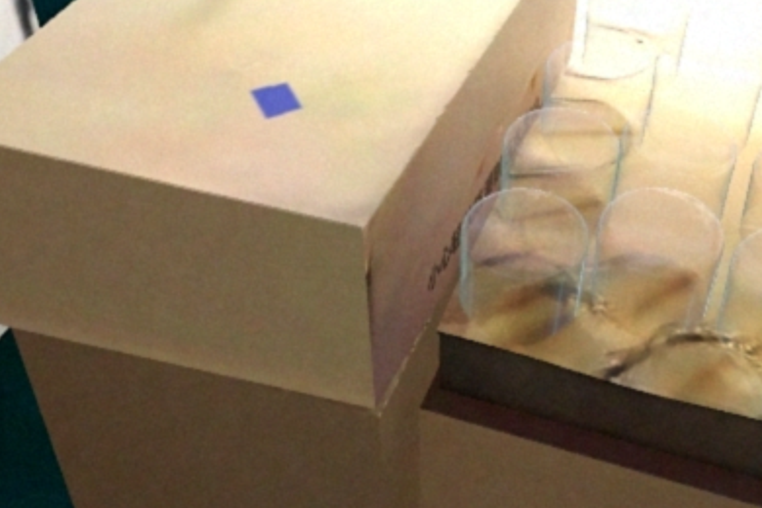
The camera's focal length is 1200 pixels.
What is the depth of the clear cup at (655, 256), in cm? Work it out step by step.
Actual size ≈ 19.4 cm
Opposite edges: (636, 335), (672, 189)
Size in pixels = √((672 − 636)² + (335 − 189)²) = 150 px
Distance = focal length × actual size / size in pixels = 1200 × 19.4 / 150 = 155.2 cm
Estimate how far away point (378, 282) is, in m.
1.339
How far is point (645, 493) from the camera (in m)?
1.565
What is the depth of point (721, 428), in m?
1.499
